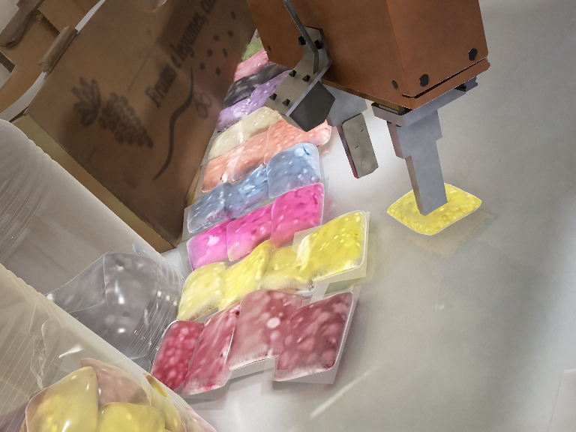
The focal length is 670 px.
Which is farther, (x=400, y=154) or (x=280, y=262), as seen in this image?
(x=280, y=262)

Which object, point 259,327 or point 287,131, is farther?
point 287,131

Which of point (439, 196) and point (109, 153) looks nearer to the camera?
point (439, 196)

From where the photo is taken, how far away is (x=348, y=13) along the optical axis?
0.299 m

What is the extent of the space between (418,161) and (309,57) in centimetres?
7.9

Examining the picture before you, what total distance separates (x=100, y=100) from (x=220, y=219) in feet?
0.465

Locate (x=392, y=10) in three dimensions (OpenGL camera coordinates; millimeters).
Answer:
(42, 82, -269)

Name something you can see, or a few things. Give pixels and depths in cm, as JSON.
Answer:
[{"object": "yellow bead packet", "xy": [405, 220], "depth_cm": 40.8}]

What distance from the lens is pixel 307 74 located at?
1.131ft

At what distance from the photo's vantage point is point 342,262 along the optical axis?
416 mm

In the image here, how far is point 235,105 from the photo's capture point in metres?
0.672

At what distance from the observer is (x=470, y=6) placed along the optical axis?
0.934 ft

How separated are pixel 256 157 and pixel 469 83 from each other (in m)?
0.290

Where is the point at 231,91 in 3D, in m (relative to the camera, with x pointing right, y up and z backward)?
(-0.059, 0.129, -0.699)

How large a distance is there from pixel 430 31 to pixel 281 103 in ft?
0.303

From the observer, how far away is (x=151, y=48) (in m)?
0.631

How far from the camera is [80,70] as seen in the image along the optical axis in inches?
21.62

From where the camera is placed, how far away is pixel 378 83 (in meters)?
0.306
